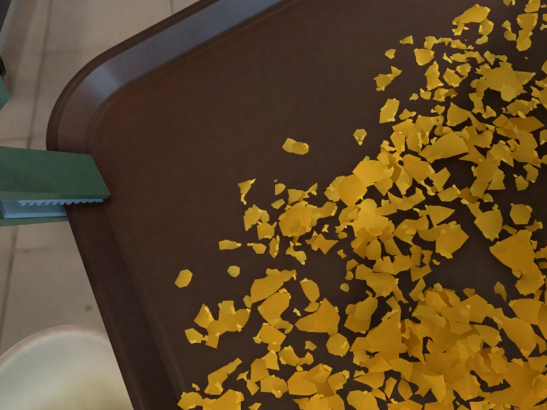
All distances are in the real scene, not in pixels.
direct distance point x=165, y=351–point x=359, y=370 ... 82 mm
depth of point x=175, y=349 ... 280 mm
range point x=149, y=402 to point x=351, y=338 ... 84 mm
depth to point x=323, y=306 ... 271 mm
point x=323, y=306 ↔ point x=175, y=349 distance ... 66 mm
